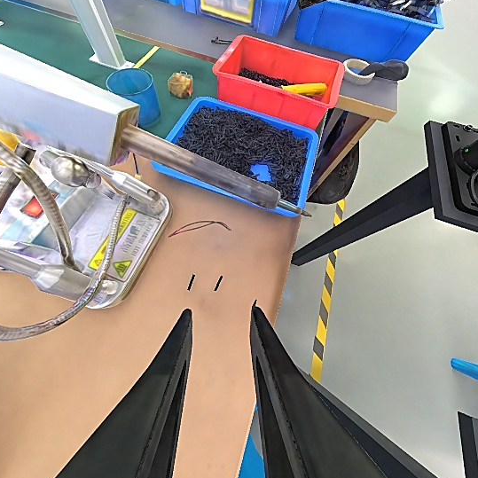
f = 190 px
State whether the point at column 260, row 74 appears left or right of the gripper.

right

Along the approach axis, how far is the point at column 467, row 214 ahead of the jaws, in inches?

7.4in

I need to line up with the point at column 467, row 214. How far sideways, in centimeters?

36.7cm to the right

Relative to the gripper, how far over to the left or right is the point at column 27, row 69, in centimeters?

8.2cm to the left

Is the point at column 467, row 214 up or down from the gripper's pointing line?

down

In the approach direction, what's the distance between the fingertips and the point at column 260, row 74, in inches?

16.0in

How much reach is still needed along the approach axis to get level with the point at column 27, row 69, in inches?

1.6in

